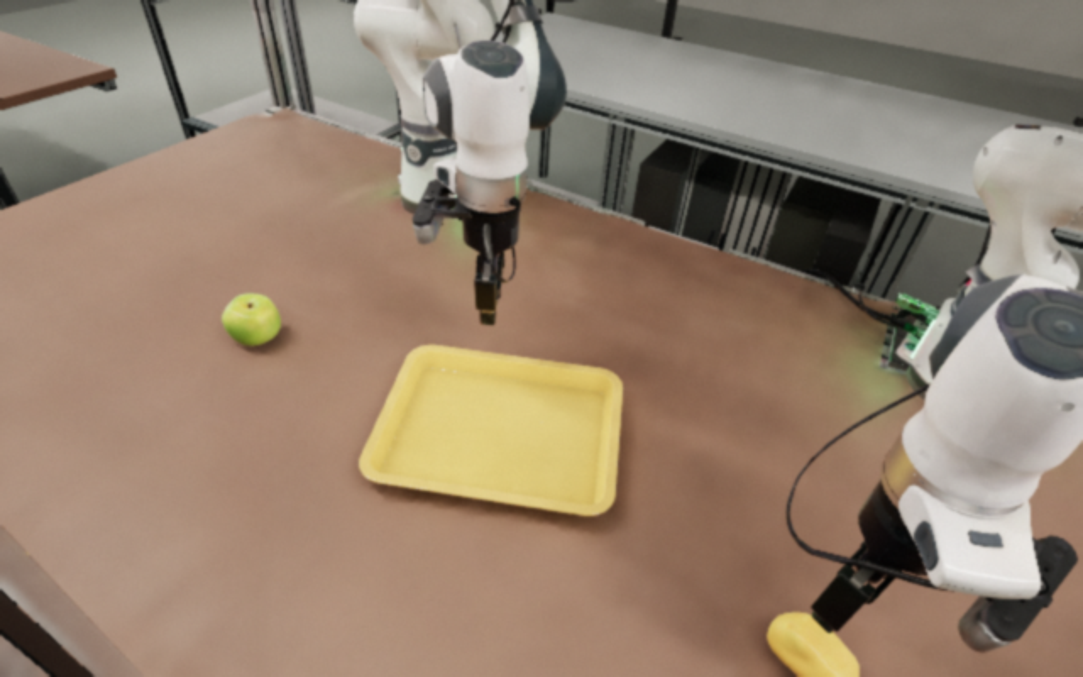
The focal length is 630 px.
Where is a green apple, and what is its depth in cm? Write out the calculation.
Location: (251, 315)
Edges: (251, 294), (251, 344)
Apparent size = 344 - 294 = 50 px
Physical size ≈ 8.2 cm
Distance from the camera = focal length × physical size / apparent size = 630 × 8.2 / 50 = 103.3 cm
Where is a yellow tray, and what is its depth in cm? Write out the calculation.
Location: (527, 430)
Edges: (382, 409), (619, 446)
Apparent size = √((619 - 382)² + (446 - 409)²) = 240 px
Physical size ≈ 33.5 cm
Distance from the camera = focal length × physical size / apparent size = 630 × 33.5 / 240 = 87.9 cm
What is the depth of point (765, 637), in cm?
70.2
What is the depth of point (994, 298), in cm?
45.5
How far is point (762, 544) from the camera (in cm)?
79.1
